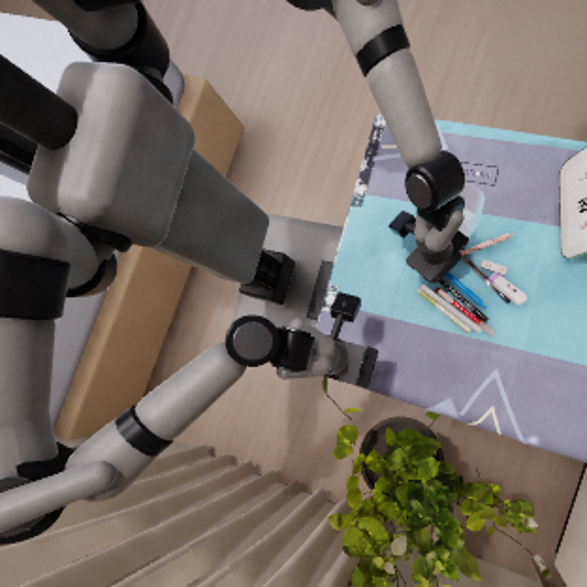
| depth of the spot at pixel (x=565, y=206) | 60.4 cm |
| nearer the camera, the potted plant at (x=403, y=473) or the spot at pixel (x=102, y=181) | the spot at pixel (x=102, y=181) |
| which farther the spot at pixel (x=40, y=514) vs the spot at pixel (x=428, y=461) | the spot at pixel (x=428, y=461) |
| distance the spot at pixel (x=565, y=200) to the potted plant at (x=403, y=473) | 69.3 cm |
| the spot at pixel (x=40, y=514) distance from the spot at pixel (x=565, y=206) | 89.2 cm |
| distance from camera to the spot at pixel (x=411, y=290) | 71.3 cm |
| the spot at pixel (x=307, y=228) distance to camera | 126.3 cm |
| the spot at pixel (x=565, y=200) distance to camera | 60.6 cm |
